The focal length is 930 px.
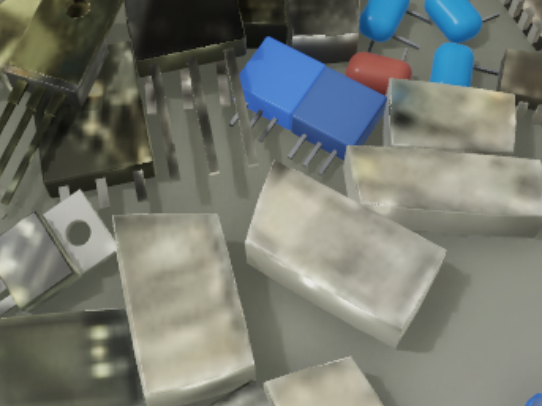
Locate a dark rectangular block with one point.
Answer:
(49, 387)

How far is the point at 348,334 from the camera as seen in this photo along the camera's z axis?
12.5 cm

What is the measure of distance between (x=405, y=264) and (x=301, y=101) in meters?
0.03

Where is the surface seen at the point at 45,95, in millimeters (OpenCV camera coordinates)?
(-33, -16, 135)

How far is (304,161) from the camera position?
13.6cm

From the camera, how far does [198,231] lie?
4.79 inches

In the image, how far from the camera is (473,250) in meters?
0.13

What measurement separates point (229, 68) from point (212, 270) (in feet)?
0.10

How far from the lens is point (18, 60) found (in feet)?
0.44

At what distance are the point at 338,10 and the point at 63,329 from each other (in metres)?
0.06

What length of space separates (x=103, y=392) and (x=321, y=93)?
0.171 feet

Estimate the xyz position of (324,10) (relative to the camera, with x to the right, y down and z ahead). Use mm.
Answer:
(7, -27, 139)

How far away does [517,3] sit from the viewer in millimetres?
141

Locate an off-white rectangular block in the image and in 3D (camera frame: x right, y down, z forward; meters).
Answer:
(193, 321), at (-0.010, 0.015, 0.116)

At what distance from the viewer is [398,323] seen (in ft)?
0.39

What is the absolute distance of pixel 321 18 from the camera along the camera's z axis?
0.14 m
